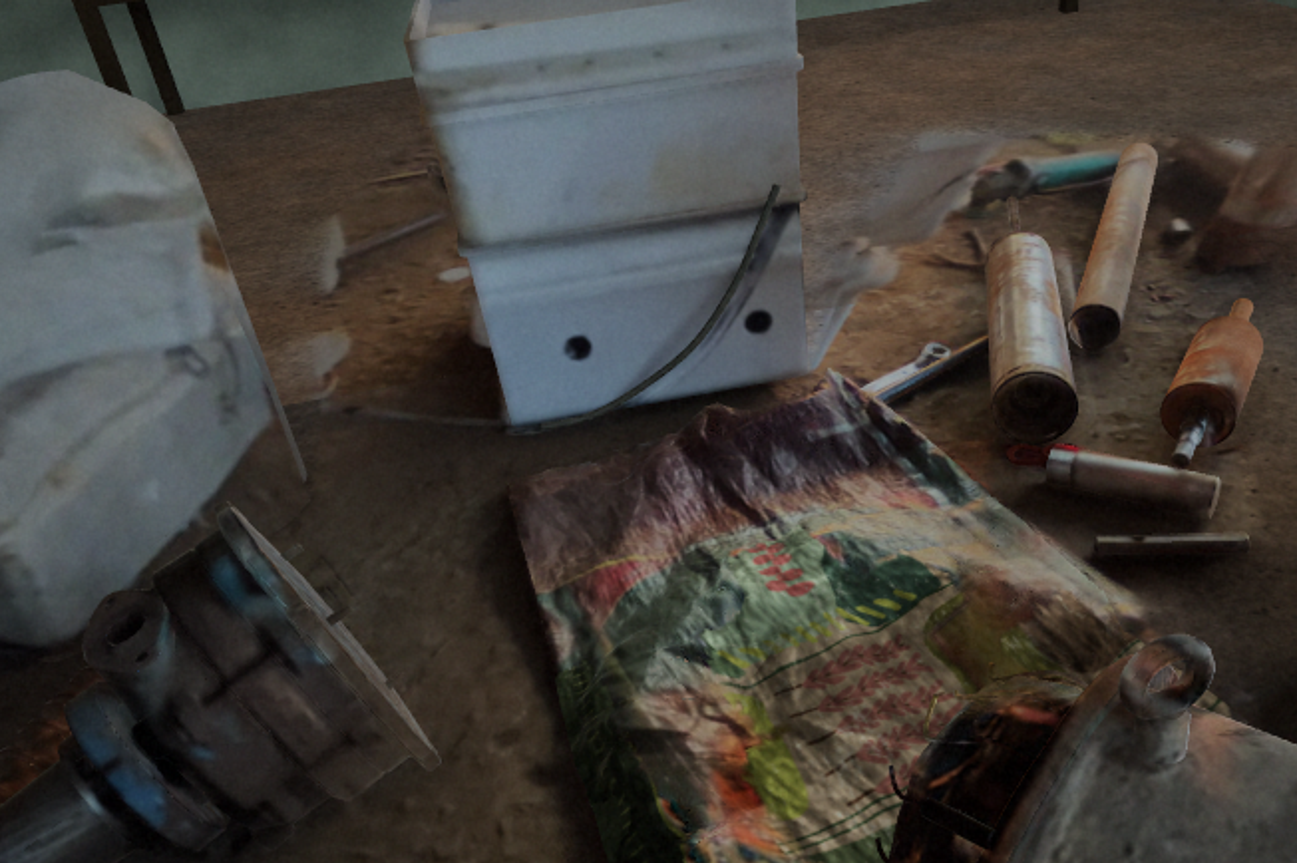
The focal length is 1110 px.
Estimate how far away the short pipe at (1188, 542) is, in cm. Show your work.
Physical size ≈ 14.5 cm
Opposite edges: (1094, 546), (1249, 541)
Apparent size = sqrt((1249 - 1094)^2 + (546 - 541)^2) = 155 px
Distance from the camera = focal length * physical size / apparent size = 1110 * 14.5 / 155 = 103.8 cm
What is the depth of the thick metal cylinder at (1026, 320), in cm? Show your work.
Physical size ≈ 8.9 cm
Opposite edges: (988, 322), (1062, 319)
Apparent size = sqrt((1062 - 988)^2 + (322 - 319)^2) = 74 px
Distance from the camera = focal length * physical size / apparent size = 1110 * 8.9 / 74 = 133.5 cm
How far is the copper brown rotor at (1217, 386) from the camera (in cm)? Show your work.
Physical size ≈ 7.7 cm
Opposite edges: (1179, 368), (1244, 399)
Apparent size = sqrt((1244 - 1179)^2 + (399 - 368)^2) = 72 px
Distance from the camera = focal length * physical size / apparent size = 1110 * 7.7 / 72 = 118.7 cm
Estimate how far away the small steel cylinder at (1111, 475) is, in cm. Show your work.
Physical size ≈ 23.7 cm
Opposite edges: (1007, 452), (1217, 499)
Apparent size = sqrt((1217 - 1007)^2 + (499 - 452)^2) = 215 px
Distance from the camera = focal length * physical size / apparent size = 1110 * 23.7 / 215 = 122.4 cm
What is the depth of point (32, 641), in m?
1.117
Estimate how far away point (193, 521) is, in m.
1.182
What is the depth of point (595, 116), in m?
1.243
